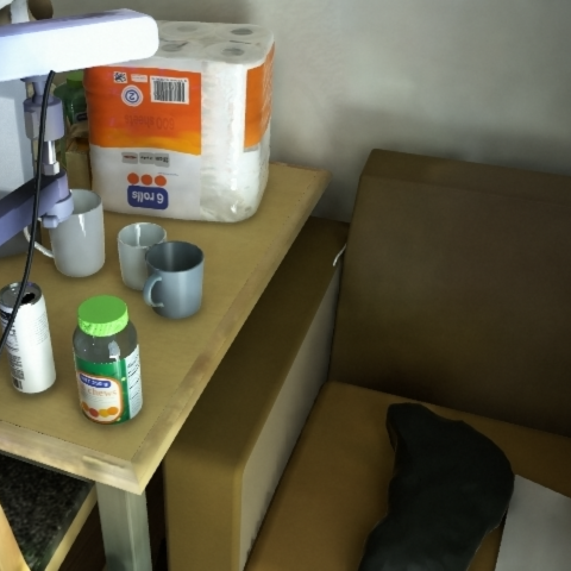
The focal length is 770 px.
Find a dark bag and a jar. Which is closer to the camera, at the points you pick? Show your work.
Dark bag: at (455, 490), depth ≈ 118.8 cm
Jar: at (98, 369), depth ≈ 92.5 cm
Comparison: 92.5 < 118.8
Closer to the camera: jar
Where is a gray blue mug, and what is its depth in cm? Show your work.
Location: (181, 278)
Edges: (170, 318), (175, 241)
Apparent size = √((175 - 170)² + (318 - 241)²) = 77 px
True size ≈ 11.9 cm
Depth = focal length · true size / apparent size = 770 · 11.9 / 77 = 119.0 cm
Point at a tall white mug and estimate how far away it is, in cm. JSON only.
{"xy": [80, 252], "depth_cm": 122.6}
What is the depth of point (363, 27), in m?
1.423
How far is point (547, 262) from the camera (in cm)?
131.6
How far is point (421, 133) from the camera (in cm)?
148.4
